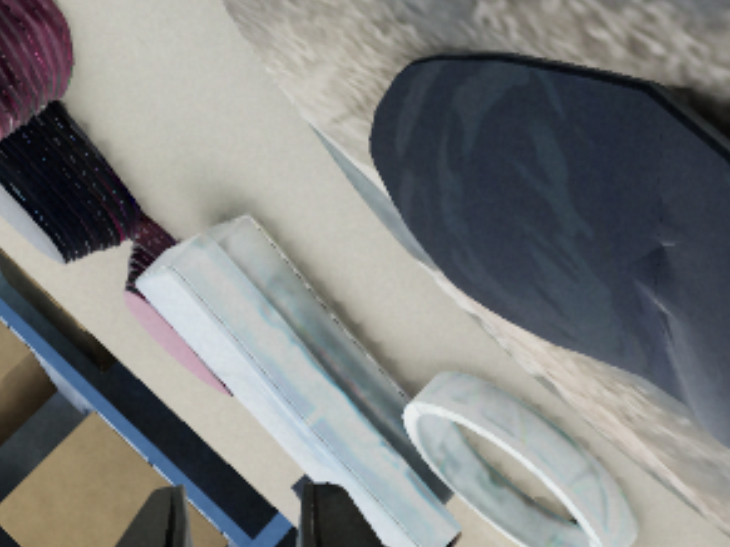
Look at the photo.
(1) When you look at this picture and think about how far things are from the camera, which would you say is nearer, the dark insole at x=568, y=159 or the white tape ring at x=502, y=410?
Solution: The dark insole.
(2) Does point x=279, y=342 or point x=580, y=31 sit farther from the camera?
Solution: Point x=279, y=342.
(3) Is point x=242, y=442 nearer than 1800 millimetres to the camera or not? True or false?
Solution: True.
(4) What is the distance between the camera and point x=254, y=327, in millimeters?
Solution: 379 millimetres.
(5) Compare point x=16, y=69 with point x=151, y=242: which one is closer to the camera?
Solution: Point x=16, y=69.
(6) Could you estimate how far point x=377, y=134 is from the camera, in millimeters?
Solution: 223 millimetres.
(7) Measure the dark insole at x=568, y=159 to the white tape ring at x=502, y=410, straight line. Give it in millimeters.
Solution: 162 millimetres.
